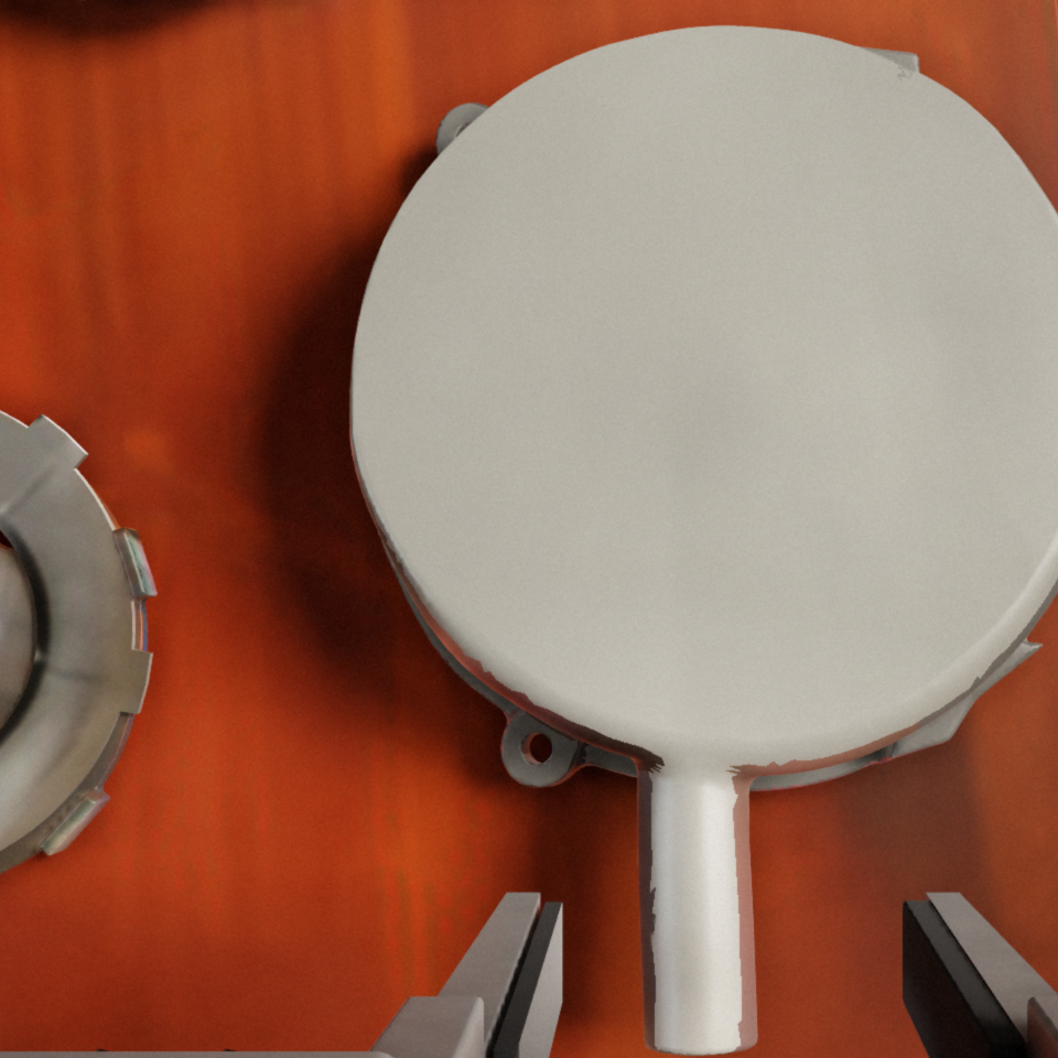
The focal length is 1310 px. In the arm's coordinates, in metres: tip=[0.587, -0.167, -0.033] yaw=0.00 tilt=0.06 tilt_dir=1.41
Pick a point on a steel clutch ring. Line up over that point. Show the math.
Steel clutch ring: pixel (69, 664)
Where the gripper would land: (720, 881)
Offset right in the picture ≈ -0.109 m
Offset up in the picture ≈ 0.032 m
Picture right, in the arm's axes = (cos(yaw), sin(yaw)) = (cos(0.00), sin(0.00)) = (1.000, 0.000)
Picture up, in the arm's axes = (-sin(yaw), cos(yaw)) = (0.000, 1.000)
Move = offset right · picture right + offset up · picture up = -0.109 · (1.000, 0.000) + 0.032 · (0.000, 1.000) = (-0.109, 0.032) m
Target = tip + move = (0.587, -0.167) + (-0.109, 0.032) = (0.478, -0.135) m
Length of the move = √((-0.109)² + 0.032²) = 0.114 m
Lined up to begin with (within 0.02 m)? 0.114 ≥ 0.02, so no
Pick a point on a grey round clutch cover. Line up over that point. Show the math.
Grey round clutch cover: pixel (740, 355)
Where the gripper would land: (720, 881)
Offset right in the picture ≈ 0.003 m
Offset up in the picture ≈ 0.079 m
Picture right, in the arm's axes = (cos(yaw), sin(yaw)) = (cos(0.00), sin(0.00)) = (1.000, 0.000)
Picture up, in the arm's axes = (-sin(yaw), cos(yaw)) = (0.000, 1.000)
Move = offset right · picture right + offset up · picture up = 0.003 · (1.000, 0.000) + 0.079 · (0.000, 1.000) = (0.003, 0.079) m
Target = tip + move = (0.587, -0.167) + (0.003, 0.079) = (0.590, -0.088) m
Length of the move = √(0.003² + 0.079²) = 0.079 m
Lined up to begin with (within 0.02 m)? 0.079 ≥ 0.02, so no
